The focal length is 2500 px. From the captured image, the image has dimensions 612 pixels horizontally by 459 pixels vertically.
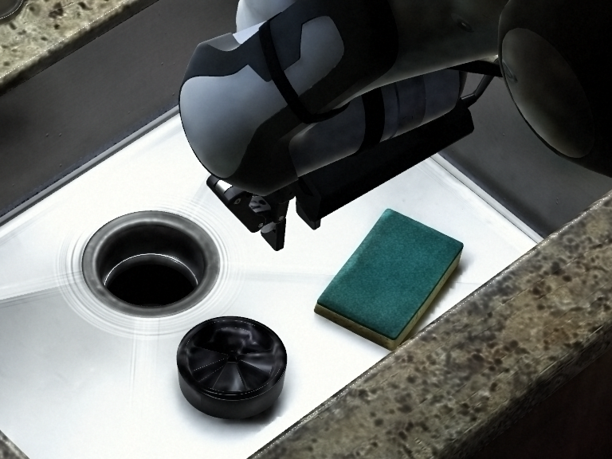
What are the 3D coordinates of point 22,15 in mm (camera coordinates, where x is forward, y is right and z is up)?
(2006, -228, 172)

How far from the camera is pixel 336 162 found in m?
1.624

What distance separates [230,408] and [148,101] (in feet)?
1.040

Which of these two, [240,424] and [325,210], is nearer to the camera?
[325,210]

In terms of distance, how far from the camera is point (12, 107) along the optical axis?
6.540 ft

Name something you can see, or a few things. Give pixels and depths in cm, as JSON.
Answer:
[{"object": "green sponge", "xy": [406, 287], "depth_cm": 202.7}, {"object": "black sink stopper", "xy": [254, 394], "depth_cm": 193.8}]

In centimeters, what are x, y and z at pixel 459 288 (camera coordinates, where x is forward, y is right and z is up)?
(205.3, 12.6, -4.8)

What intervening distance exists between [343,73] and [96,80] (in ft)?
2.350

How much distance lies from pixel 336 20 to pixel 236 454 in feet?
2.152

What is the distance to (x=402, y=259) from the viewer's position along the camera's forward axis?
6.712 feet

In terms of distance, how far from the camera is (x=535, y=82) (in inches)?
44.90

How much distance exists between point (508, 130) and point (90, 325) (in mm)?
376

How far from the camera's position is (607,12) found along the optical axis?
1.119 meters

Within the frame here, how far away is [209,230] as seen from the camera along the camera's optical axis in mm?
2086

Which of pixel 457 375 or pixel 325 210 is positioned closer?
pixel 325 210

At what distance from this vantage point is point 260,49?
142.7cm

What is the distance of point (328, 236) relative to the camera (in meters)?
2.084
